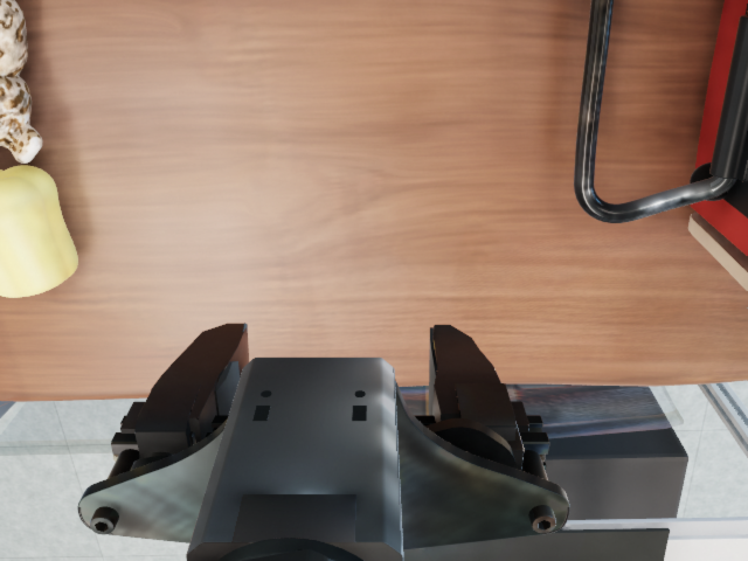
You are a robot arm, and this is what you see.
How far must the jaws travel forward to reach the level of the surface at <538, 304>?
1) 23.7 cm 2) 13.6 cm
2)
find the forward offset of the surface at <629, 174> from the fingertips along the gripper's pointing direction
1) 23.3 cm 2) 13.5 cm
2)
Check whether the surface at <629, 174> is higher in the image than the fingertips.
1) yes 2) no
1)
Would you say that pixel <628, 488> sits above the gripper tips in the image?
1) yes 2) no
2)
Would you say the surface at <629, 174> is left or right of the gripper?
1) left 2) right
2)
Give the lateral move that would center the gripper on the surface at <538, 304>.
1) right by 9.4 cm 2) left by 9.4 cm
1)
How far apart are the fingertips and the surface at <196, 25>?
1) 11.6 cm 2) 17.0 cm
2)
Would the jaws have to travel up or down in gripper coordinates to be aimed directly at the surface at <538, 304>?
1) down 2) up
1)
